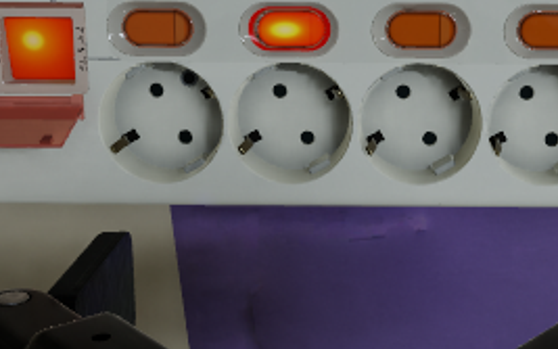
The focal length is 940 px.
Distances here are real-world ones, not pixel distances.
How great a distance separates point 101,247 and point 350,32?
0.140m

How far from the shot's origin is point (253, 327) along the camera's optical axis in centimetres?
36.5

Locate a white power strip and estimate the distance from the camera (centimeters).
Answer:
(416,40), 29.2 centimeters

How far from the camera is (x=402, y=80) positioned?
0.312 m

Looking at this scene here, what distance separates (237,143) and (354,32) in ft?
0.178

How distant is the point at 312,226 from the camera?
1.158 feet

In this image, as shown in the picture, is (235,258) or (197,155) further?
(235,258)

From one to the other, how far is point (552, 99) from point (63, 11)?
0.162m

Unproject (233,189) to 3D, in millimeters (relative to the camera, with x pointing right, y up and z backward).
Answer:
(-15, -5, -309)

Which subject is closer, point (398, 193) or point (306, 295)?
point (398, 193)

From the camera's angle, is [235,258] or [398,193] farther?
[235,258]

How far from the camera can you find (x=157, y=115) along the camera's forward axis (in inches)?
12.68

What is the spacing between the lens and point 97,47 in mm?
302

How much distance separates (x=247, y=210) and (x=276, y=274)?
0.028 meters

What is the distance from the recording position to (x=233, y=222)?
355mm

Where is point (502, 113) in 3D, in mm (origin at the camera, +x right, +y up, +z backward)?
(76, 20, -312)

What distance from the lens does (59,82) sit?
0.308 meters

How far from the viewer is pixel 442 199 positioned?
1.000ft
